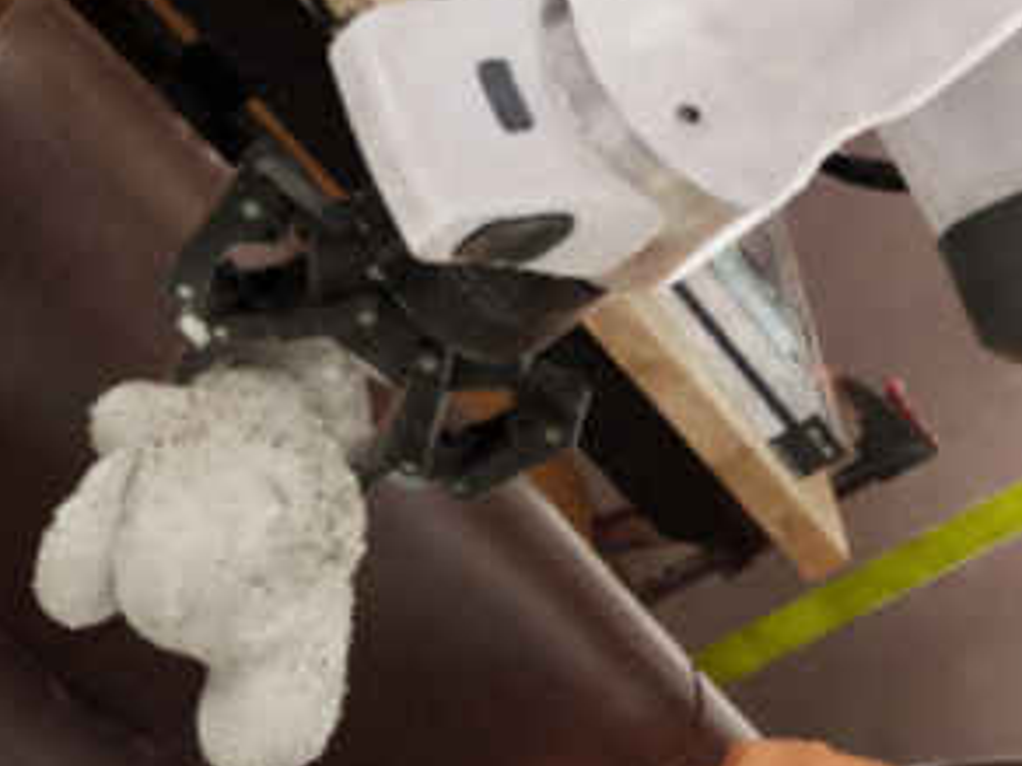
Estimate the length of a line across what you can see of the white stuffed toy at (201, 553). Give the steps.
Real span: about 9.1 cm
Opposite edges: (45, 535), (353, 571)
Span in the image = sqrt((353 - 45)^2 + (571 - 535)^2) = 310 px
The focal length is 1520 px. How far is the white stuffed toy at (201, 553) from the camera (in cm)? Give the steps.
Distance from the camera = focal length * real span / span in the image = 1520 * 9.1 / 310 = 44.6 cm
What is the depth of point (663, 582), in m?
1.121
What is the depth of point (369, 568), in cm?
75.4
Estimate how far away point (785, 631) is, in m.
2.278
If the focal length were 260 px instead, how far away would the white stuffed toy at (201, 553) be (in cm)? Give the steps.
Distance from the camera = focal length * real span / span in the image = 260 * 9.1 / 310 = 7.6 cm
